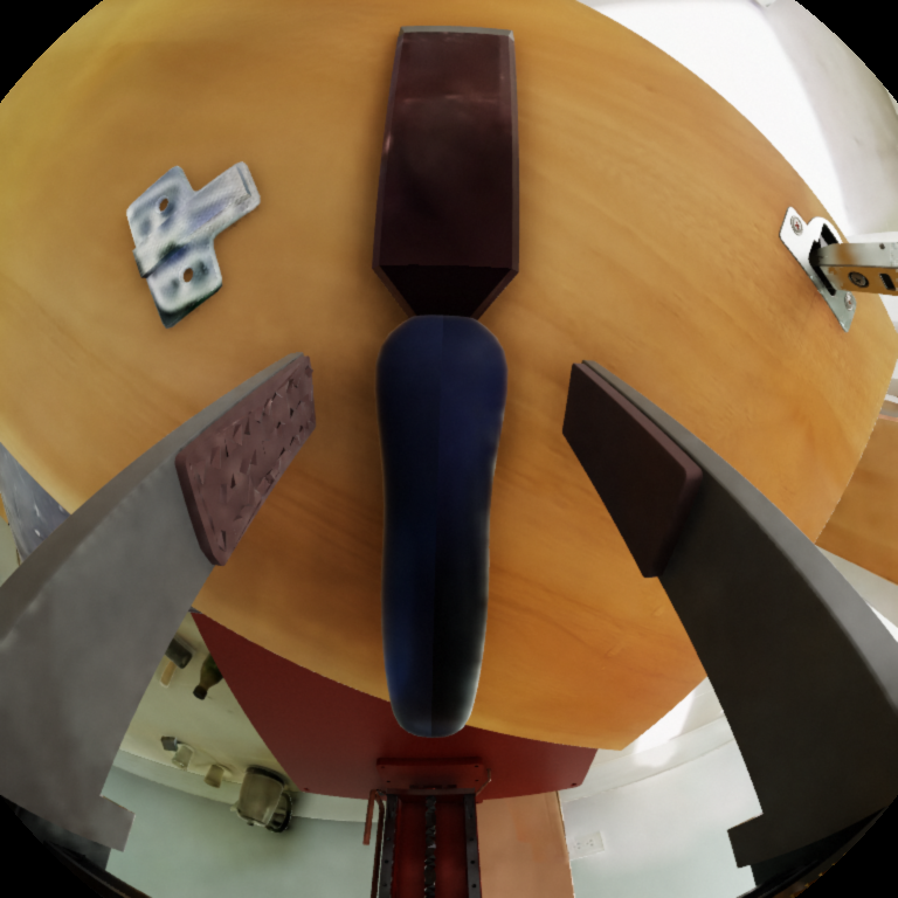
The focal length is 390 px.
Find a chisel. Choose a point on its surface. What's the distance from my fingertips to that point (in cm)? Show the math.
Where the fingertips would meet: pixel (441, 393), depth ≈ 9.6 cm
Chisel: pixel (435, 488), depth ≈ 8.9 cm
Forward = object depth − fingertip depth = 8.9 − 9.6 = -0.7 cm
Right of the fingertips ≈ -0.1 cm
Down from the fingertips ≈ 2.3 cm
Straight-line distance = √(forward² + right² + down²) = √((-0.7)² + (-0.1)² + 2.3²) = 2.4 cm
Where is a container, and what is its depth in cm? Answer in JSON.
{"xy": [254, 787], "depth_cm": 86.9}
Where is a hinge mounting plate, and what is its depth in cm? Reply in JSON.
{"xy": [213, 208], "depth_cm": 9.0}
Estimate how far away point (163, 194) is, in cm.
9.0
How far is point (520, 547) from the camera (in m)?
0.130
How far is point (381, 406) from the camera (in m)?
0.089
